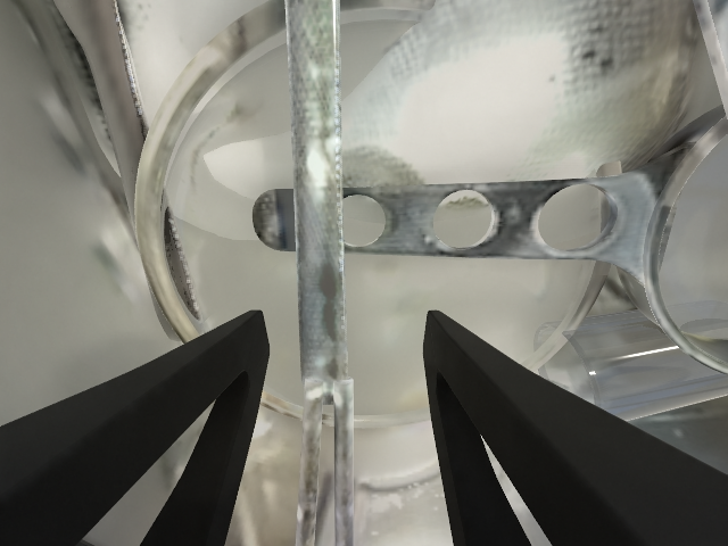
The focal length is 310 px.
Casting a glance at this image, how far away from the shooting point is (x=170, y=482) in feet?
0.411

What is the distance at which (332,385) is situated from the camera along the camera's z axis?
0.085 metres

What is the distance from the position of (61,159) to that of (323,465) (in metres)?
0.165

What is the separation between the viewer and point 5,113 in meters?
0.082

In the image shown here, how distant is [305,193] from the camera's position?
0.077 metres

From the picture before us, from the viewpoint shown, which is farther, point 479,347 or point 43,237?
point 43,237

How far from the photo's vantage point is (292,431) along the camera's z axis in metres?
0.170

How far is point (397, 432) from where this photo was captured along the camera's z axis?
0.169 meters

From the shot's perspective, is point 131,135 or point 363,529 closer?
point 131,135

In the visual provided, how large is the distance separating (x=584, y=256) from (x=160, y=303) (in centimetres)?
15.9

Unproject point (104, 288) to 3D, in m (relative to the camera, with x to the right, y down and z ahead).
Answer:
(-0.092, 0.005, 0.108)

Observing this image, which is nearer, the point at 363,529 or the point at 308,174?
the point at 308,174

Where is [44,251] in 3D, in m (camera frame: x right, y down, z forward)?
(-0.094, -0.006, 0.090)

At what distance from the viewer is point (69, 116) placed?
0.098 meters

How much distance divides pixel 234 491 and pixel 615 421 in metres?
0.066

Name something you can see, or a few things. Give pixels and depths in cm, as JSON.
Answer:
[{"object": "long metal utensil", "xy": [321, 220], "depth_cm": 7.8}]

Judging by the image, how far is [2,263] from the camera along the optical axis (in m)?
0.081

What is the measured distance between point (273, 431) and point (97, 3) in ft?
0.593
